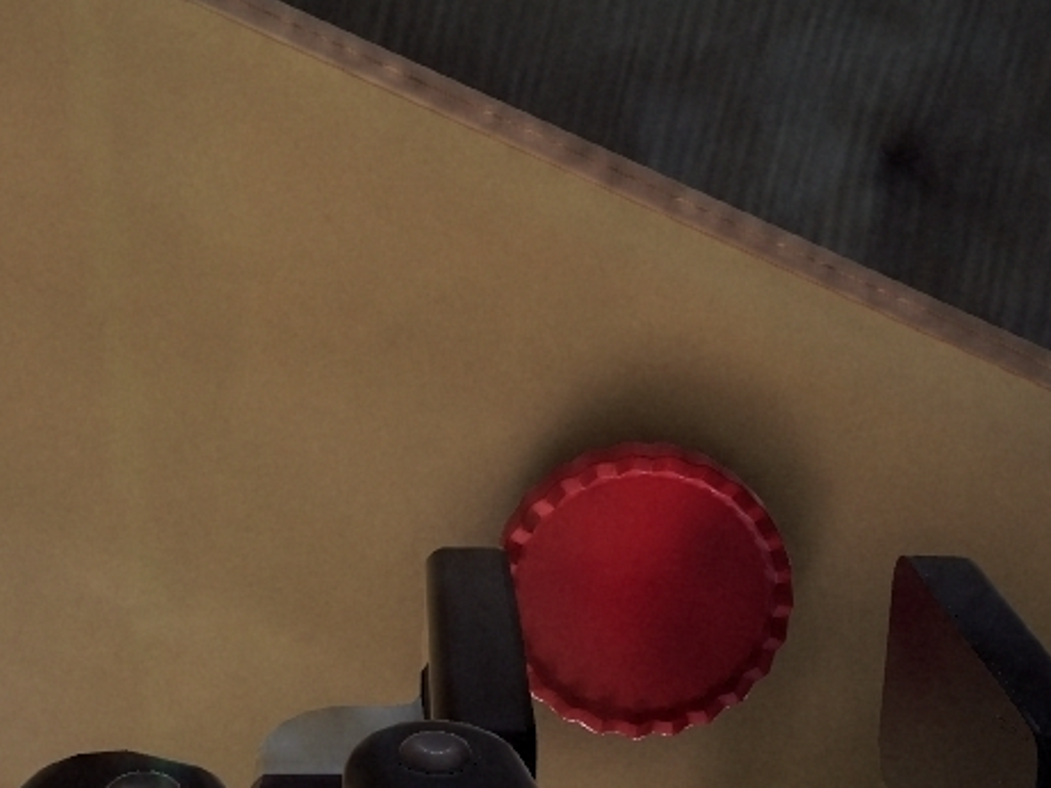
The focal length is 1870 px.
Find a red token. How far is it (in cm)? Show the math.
Position in the image: (607, 543)
Opposite edges: (619, 444), (683, 730)
Size in the image = √((683 - 619)² + (730 - 444)²) = 293 px
Physical size ≈ 3.3 cm
Distance from the camera = focal length × physical size / size in the image = 1870 × 3.3 / 293 = 21.1 cm
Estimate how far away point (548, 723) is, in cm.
21.1
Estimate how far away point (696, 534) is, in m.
0.202
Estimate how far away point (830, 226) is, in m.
0.467
